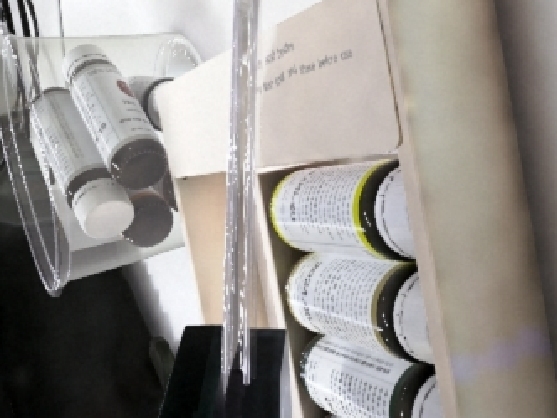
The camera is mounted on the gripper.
distance from camera to the clear plastic container at x=99, y=141? -> 31.7cm
What's the camera's distance to the spot at x=61, y=358? -> 54.0cm
How far away does the white bottle at x=317, y=195 sit from the point where this was shot? -> 20.5cm
Is the gap between the camera and the spot at x=29, y=381 smaller than 30cm? Return a boolean. -> False
For the log: distance between the white bottle at x=317, y=195 and the spot at x=317, y=292? -> 2.8cm
